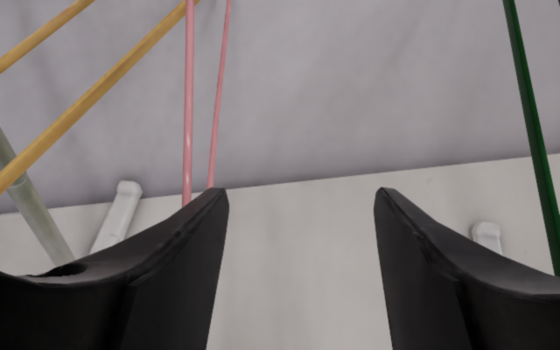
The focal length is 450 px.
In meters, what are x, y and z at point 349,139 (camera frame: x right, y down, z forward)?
(0.106, -0.054, 0.694)

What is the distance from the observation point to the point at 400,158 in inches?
29.32

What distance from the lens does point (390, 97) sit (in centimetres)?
63.9

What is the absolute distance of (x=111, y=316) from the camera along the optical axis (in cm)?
6.9

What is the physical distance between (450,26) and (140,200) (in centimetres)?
49.6

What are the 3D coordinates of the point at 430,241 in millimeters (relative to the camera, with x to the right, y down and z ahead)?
(31, 14, 95)

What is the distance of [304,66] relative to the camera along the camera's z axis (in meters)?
0.579

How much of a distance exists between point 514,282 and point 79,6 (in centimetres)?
32.2

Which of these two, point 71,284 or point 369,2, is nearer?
point 71,284

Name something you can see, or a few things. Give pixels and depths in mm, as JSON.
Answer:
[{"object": "clothes rack", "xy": [35, 209], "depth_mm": 432}, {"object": "green hanger", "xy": [545, 180], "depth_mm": 286}, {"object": "yellow hanger", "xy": [59, 129], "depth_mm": 327}, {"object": "pink hanger", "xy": [189, 37], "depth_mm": 229}]

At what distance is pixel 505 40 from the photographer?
58.8 cm

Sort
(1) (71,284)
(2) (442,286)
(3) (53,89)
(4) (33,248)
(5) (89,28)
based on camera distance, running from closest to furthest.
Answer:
(1) (71,284)
(2) (442,286)
(5) (89,28)
(3) (53,89)
(4) (33,248)

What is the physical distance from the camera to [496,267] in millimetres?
79

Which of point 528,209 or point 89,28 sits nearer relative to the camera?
point 89,28

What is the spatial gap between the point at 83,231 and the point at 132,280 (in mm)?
641

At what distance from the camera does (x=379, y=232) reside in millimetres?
142

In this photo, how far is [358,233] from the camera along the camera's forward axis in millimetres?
651

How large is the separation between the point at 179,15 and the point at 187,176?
257mm
